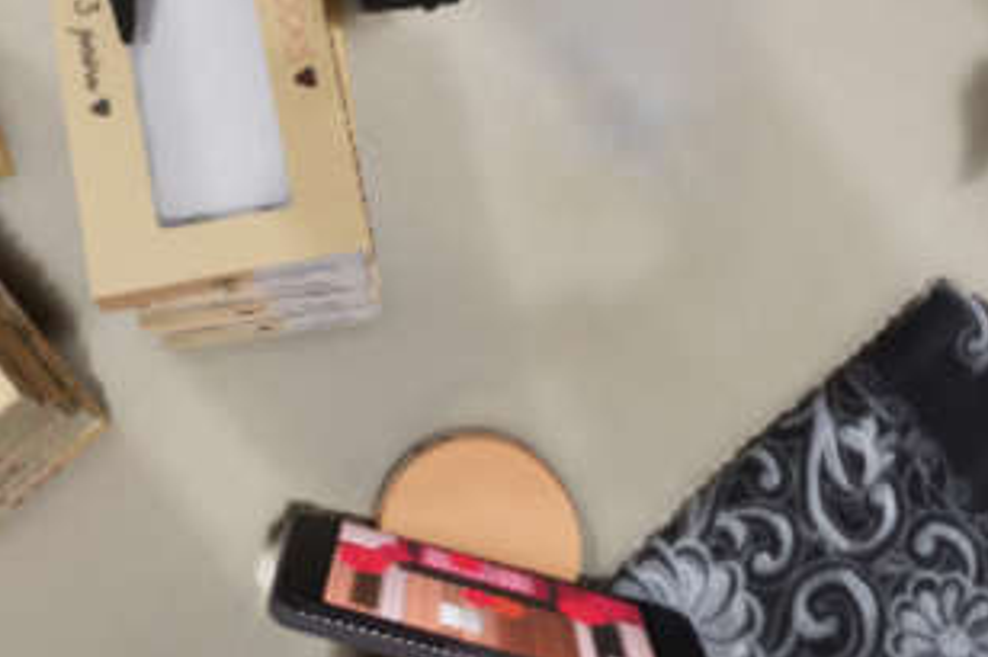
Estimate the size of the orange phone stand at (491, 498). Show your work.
Physical size ≈ 8.1 cm
Edge pixels: (397, 473), (579, 521)
Size in pixels = √((579 − 397)² + (521 − 473)²) = 188 px
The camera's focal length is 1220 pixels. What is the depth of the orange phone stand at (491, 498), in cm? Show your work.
Depth = focal length × physical size ÷ size in pixels = 1220 × 8.1 ÷ 188 = 52.6 cm
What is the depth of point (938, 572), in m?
0.54
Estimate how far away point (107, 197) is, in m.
0.42
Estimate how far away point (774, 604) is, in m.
0.52
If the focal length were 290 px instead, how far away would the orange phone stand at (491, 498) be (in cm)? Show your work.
Depth = focal length × physical size ÷ size in pixels = 290 × 8.1 ÷ 188 = 12.5 cm
